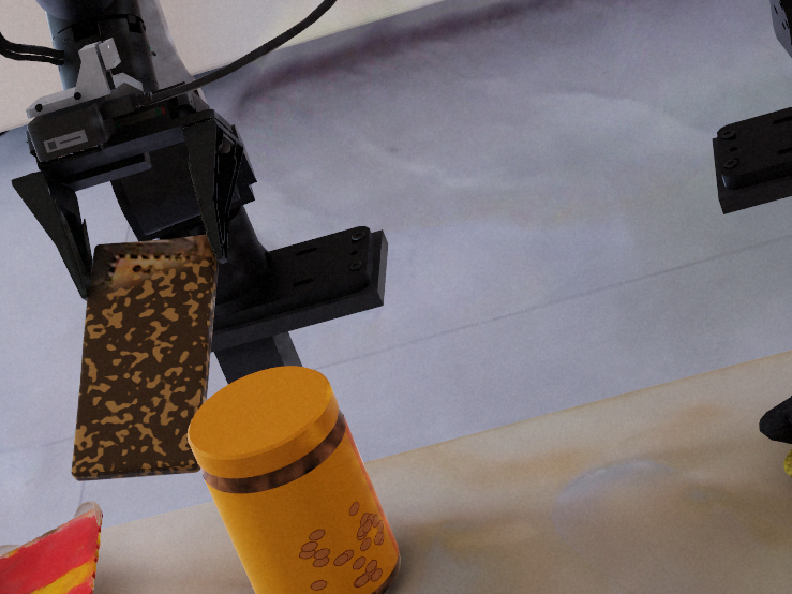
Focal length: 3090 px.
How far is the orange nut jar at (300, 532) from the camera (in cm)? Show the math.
Real size ≈ 7.5 cm
Edges: (240, 558), (378, 499)
Size in the image = √((378 - 240)² + (558 - 499)²) = 150 px
Depth = focal length · real size / size in the image = 3090 · 7.5 / 150 = 154.5 cm
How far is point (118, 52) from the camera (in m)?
1.842
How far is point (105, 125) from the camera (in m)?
1.777
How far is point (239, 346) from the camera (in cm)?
208.8
